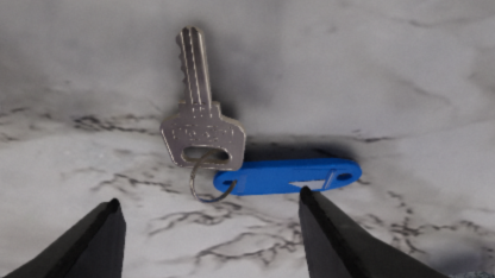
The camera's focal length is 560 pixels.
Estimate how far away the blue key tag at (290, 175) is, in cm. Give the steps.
Actual span ≈ 4.9 cm
Edge pixels: (213, 180), (361, 172)
Span in the image = √((361 - 213)² + (180 - 172)²) = 148 px
Depth = focal length × actual span / span in the image = 560 × 4.9 / 148 = 18.5 cm
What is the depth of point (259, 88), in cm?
16.2
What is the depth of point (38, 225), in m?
0.194
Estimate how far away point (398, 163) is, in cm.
19.2
